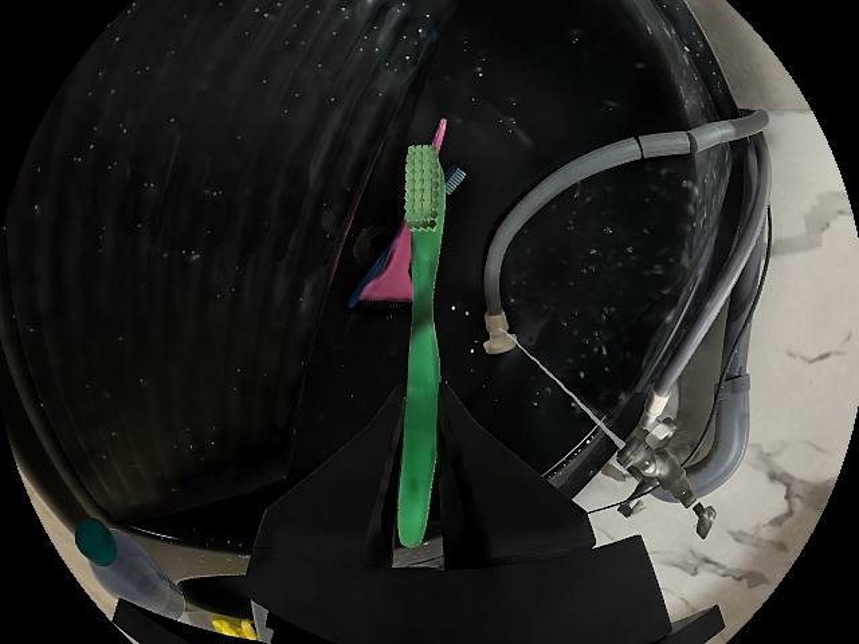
[INFO] the grey hose near (505, 344) distance from lens: 344 millimetres
[INFO] the grey hose near (505, 344) offset from gripper (L/R): 95 millimetres right
